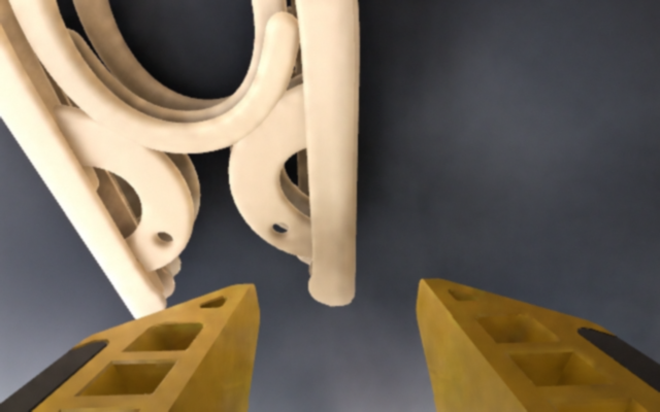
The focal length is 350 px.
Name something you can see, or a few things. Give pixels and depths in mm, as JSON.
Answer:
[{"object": "beige folding hanger", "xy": [31, 109], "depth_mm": 68}]

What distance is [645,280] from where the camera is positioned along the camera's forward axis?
137mm

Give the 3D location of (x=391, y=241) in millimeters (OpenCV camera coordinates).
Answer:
(22, 13, 124)

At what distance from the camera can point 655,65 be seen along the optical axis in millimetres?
94

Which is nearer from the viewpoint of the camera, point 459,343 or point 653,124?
point 459,343

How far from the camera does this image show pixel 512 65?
9.3 centimetres

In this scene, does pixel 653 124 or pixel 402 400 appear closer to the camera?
pixel 653 124

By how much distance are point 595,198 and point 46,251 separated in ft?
0.617

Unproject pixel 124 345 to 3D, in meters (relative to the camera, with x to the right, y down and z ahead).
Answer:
(-0.037, 0.025, 0.063)

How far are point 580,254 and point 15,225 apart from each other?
0.197 meters

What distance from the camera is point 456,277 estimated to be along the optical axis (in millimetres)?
134

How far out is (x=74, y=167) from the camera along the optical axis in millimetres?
75

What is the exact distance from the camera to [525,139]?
10.4 centimetres

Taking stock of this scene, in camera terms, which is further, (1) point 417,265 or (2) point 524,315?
(1) point 417,265

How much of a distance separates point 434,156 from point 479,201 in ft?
0.078

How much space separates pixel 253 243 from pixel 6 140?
3.02 inches

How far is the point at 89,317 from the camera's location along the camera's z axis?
0.141 metres

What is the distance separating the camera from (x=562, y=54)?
0.091m
